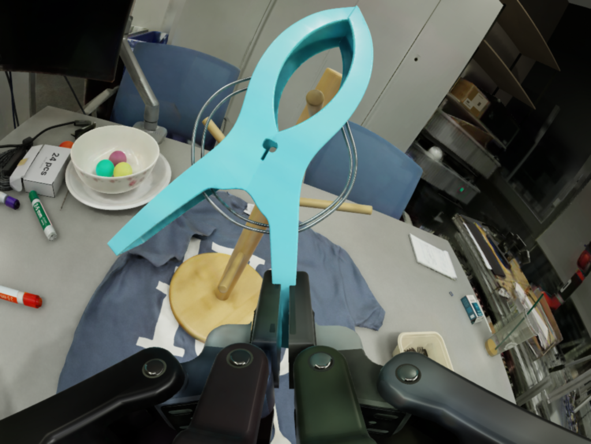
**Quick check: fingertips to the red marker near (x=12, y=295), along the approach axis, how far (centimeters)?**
~6.7 cm

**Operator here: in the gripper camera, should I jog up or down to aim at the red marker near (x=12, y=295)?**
down

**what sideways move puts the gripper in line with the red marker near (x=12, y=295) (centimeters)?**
left: 37.6 cm

